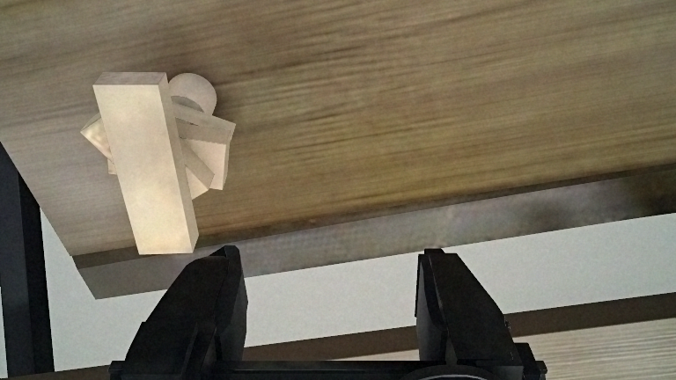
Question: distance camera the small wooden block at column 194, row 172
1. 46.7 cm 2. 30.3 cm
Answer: 2

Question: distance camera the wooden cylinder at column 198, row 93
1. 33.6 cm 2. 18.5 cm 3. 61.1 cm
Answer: 1

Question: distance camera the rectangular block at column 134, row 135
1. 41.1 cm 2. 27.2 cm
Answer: 2

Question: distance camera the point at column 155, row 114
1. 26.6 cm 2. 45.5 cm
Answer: 1

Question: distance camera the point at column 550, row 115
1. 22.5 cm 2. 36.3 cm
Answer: 2

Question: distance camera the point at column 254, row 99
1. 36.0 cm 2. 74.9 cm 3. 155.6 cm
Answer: 1

